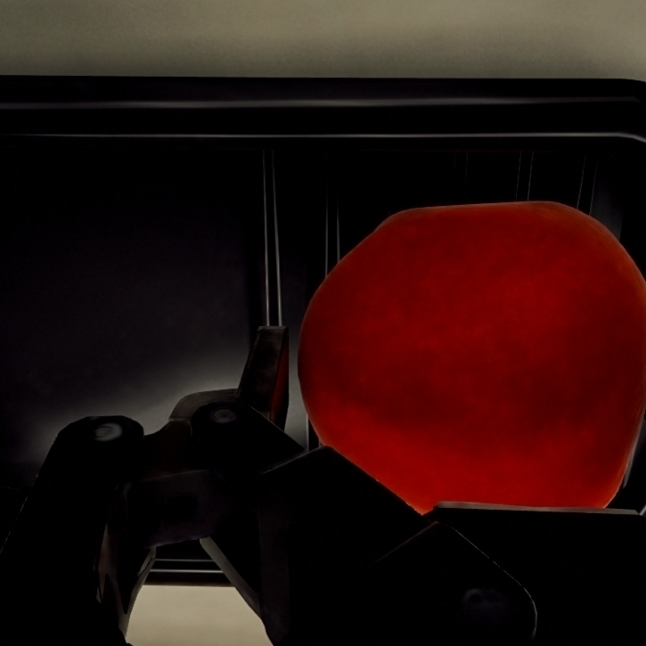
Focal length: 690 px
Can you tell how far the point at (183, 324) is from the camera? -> 0.210 m
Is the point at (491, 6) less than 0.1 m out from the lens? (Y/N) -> N
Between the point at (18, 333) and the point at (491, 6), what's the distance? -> 0.165 m
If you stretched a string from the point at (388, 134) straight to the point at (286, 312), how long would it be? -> 0.070 m
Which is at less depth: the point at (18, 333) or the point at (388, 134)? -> the point at (388, 134)
